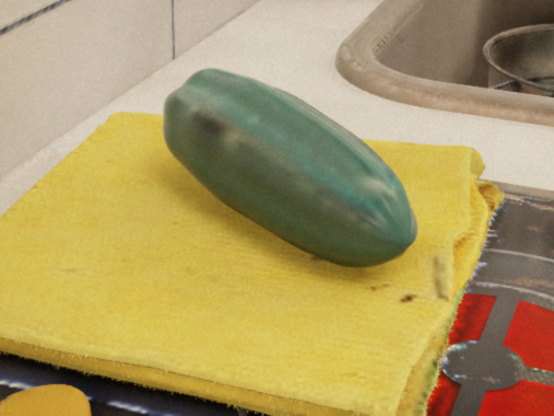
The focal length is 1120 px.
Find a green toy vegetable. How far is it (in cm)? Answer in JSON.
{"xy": [292, 164], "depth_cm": 21.0}
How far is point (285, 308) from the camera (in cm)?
20.3
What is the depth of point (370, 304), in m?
0.20
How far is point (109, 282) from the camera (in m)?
0.21
